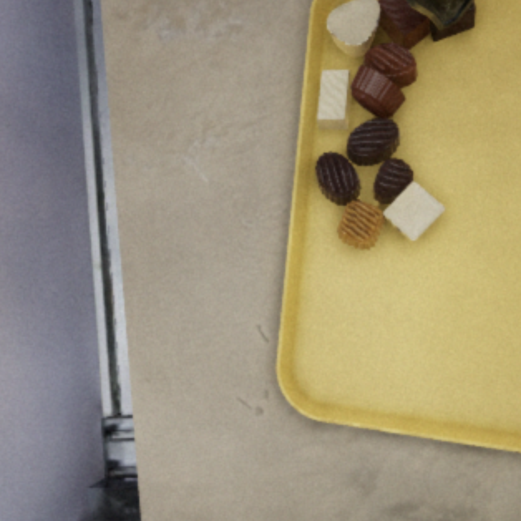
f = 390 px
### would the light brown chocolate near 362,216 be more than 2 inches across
No.

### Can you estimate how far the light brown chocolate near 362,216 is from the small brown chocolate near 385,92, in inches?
3 inches.

